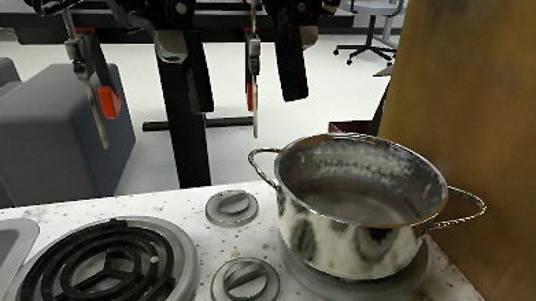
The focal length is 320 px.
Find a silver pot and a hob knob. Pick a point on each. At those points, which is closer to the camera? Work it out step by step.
Silver pot: pixel (326, 192), depth ≈ 31.8 cm
Hob knob: pixel (251, 278), depth ≈ 23.9 cm
Depths: 23.9 < 31.8
Answer: hob knob
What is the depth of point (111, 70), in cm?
130.7
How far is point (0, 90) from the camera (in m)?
1.453
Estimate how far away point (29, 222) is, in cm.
29.4
